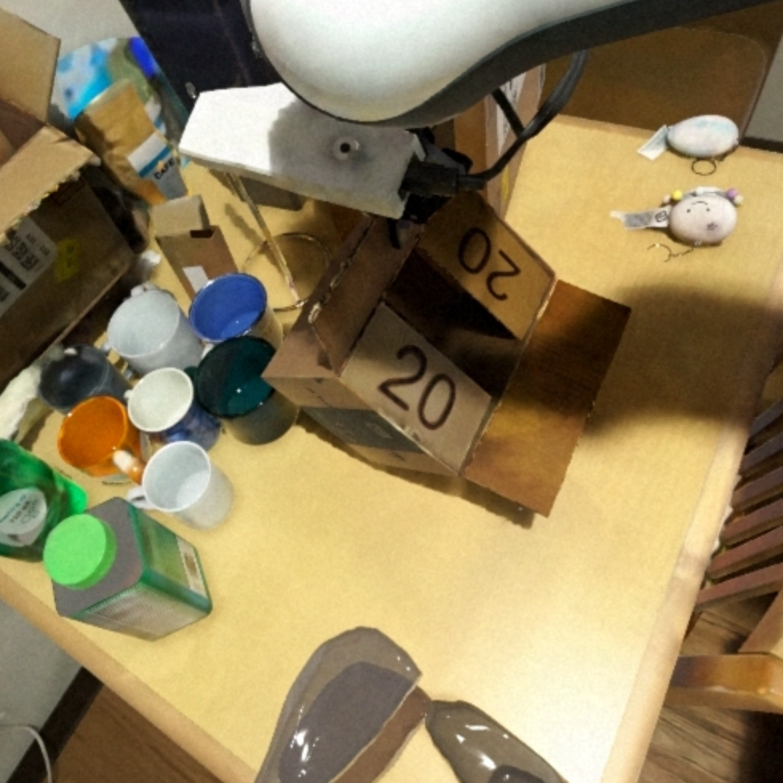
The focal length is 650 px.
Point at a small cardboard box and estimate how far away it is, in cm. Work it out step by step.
Location: (184, 222)
Edges: (164, 256), (218, 226)
Size in the image = sqrt((218 - 164)**2 + (256 - 226)**2) = 62 px
True size ~ 8.1 cm
Distance = focal length * true size / size in the image = 650 * 8.1 / 62 = 84.9 cm
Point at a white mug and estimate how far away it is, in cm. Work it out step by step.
Location: (194, 492)
Edges: (148, 463), (226, 517)
Size in the image = sqrt((226 - 148)**2 + (517 - 463)**2) = 95 px
True size ~ 10.5 cm
Distance = focal length * true size / size in the image = 650 * 10.5 / 95 = 71.8 cm
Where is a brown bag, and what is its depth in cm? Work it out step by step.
Location: (120, 149)
Edges: (105, 170), (161, 134)
Size in the image = sqrt((161 - 105)**2 + (170 - 134)**2) = 67 px
True size ~ 9.1 cm
Distance = focal length * true size / size in the image = 650 * 9.1 / 67 = 88.3 cm
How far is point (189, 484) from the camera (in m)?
0.76
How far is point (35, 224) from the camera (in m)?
0.70
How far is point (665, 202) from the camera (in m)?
0.78
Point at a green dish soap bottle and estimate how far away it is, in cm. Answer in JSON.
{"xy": [21, 496], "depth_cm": 68.1}
